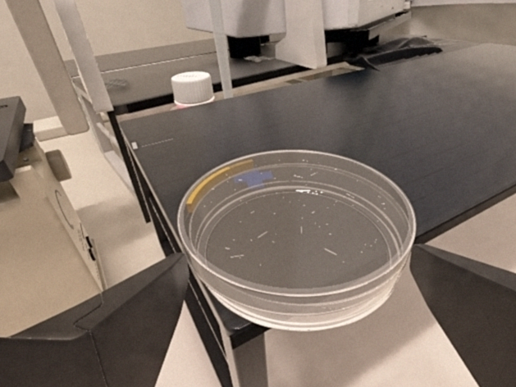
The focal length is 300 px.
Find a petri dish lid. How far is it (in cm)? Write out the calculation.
Position in the image: (252, 248)
Edge pixels: (178, 233), (415, 233)
Span in the image = 415 − 178 = 237 px
Real span ≈ 8.4 cm
Depth = focal length × real span ÷ span in the image = 300 × 8.4 ÷ 237 = 10.6 cm
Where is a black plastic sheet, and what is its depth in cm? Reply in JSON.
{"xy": [374, 61], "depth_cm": 38.4}
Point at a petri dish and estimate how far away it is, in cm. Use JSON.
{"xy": [365, 306], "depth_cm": 9.6}
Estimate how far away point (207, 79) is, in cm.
30.1
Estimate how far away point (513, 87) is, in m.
0.289
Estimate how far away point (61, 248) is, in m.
0.236
